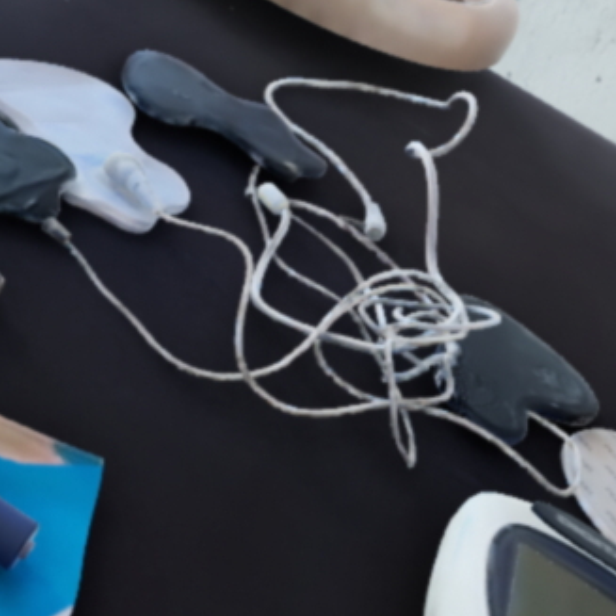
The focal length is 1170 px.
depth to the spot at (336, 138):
18.2 in
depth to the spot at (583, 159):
23.4 in
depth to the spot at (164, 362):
11.8 in
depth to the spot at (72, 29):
16.4 in
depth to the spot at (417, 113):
20.8 in
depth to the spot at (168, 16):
18.5 in
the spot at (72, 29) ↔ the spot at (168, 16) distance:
2.5 in
